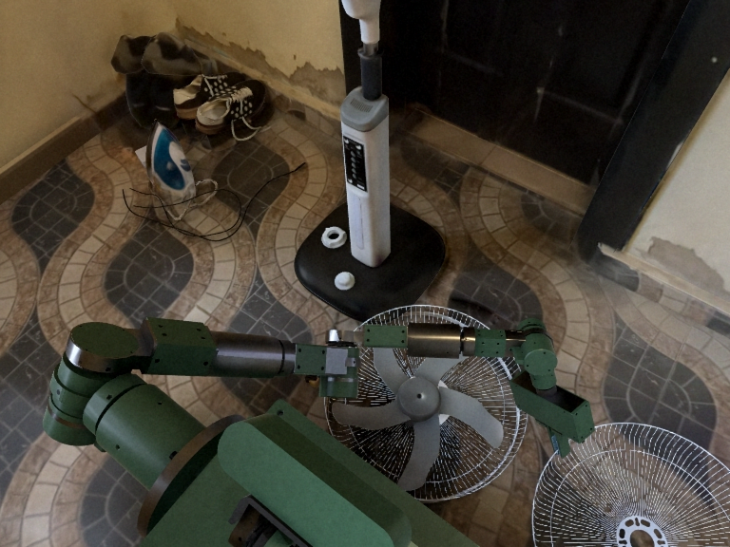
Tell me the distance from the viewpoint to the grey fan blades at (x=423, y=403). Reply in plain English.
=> The grey fan blades at (x=423, y=403) have a depth from the camera of 1.14 m.
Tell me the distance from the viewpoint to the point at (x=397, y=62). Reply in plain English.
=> The estimated depth of the point at (x=397, y=62) from the camera is 1.47 m.
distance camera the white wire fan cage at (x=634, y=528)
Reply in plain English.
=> The image puts the white wire fan cage at (x=634, y=528) at a depth of 1.02 m.
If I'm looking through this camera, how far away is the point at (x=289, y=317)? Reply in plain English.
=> The point at (x=289, y=317) sits 1.33 m from the camera.
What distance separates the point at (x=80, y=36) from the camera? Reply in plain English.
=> The point at (x=80, y=36) is at a depth of 1.53 m.
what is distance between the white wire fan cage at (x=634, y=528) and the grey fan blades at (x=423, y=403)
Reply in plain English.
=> Measured point to point, the white wire fan cage at (x=634, y=528) and the grey fan blades at (x=423, y=403) are 0.45 m apart.
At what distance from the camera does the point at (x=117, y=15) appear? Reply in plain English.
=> The distance between the lens and the point at (x=117, y=15) is 1.59 m.
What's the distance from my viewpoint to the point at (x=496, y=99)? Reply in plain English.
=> The z-distance from the camera to the point at (x=496, y=99) is 1.48 m.
